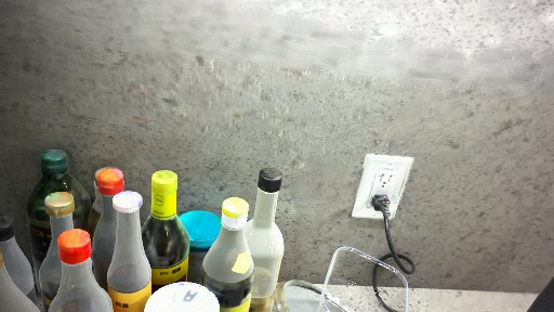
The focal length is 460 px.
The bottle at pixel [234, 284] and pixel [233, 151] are nineteen centimetres apart.
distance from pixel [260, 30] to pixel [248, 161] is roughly nineteen centimetres
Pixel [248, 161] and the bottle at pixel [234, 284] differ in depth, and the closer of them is the bottle at pixel [234, 284].
